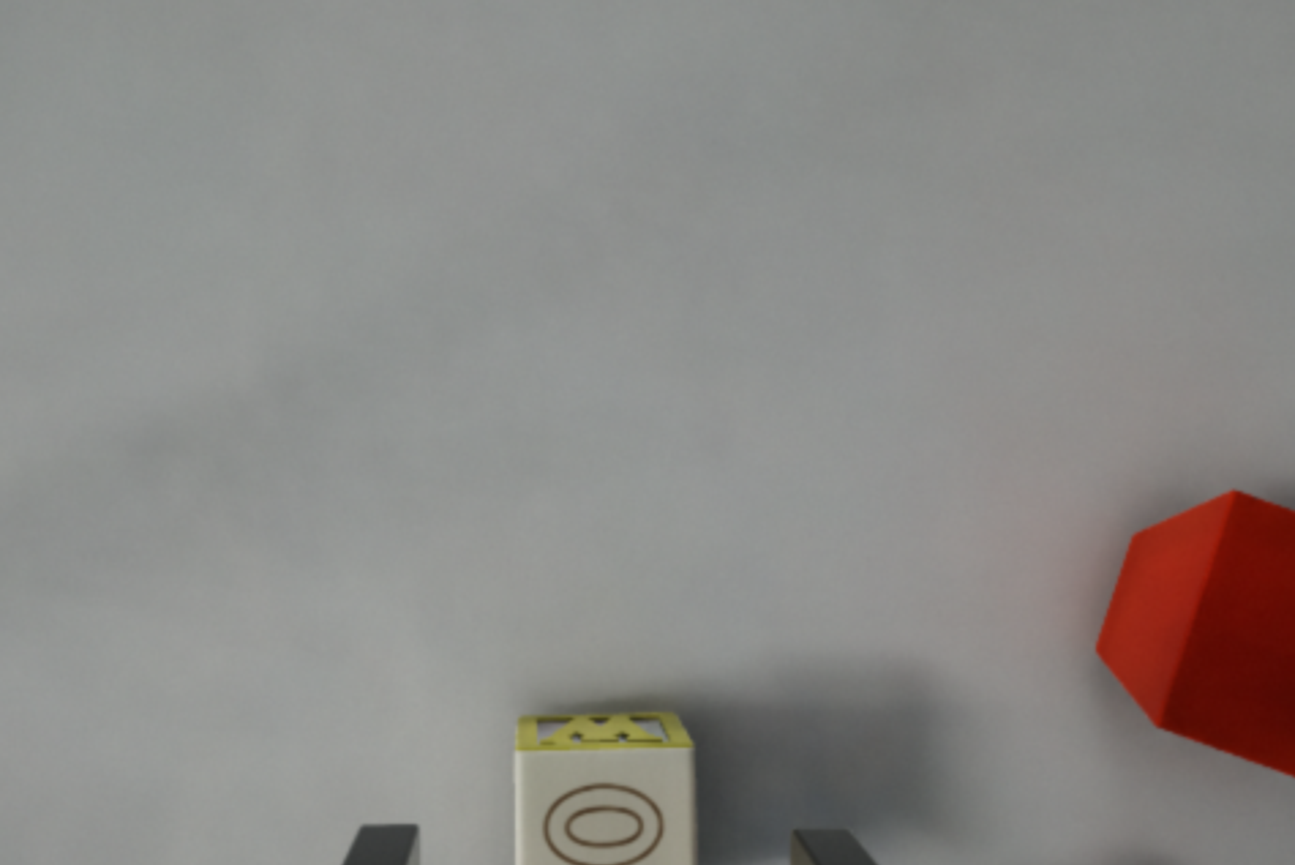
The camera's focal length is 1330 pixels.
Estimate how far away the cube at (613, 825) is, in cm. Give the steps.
True size ≈ 2.9 cm
Opposite edges: (515, 825), (697, 825)
Apparent size = 697 - 515 = 182 px
Distance from the camera = focal length · true size / apparent size = 1330 · 2.9 / 182 = 21.2 cm
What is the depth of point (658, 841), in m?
0.215
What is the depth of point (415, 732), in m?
0.246
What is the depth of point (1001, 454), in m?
0.249
